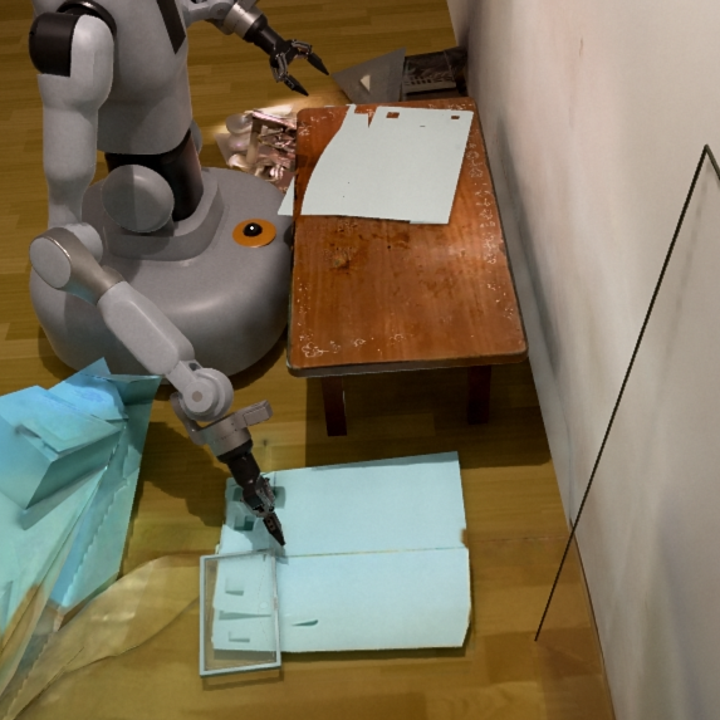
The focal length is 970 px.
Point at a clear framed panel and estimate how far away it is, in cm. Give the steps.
Location: (229, 620)
Edges: (199, 614), (278, 611)
Size in pixels = sqrt((278 - 199)^2 + (614 - 611)^2) = 79 px
Physical size: about 13.8 cm
Distance = focal length * physical size / size in pixels = 970 * 13.8 / 79 = 169.4 cm
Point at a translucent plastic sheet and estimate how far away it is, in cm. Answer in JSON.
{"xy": [99, 626], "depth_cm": 170.8}
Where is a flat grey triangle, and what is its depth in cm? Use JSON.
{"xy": [373, 77], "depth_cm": 288.0}
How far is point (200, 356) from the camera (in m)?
1.988
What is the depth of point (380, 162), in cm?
209.8
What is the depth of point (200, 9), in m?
2.087
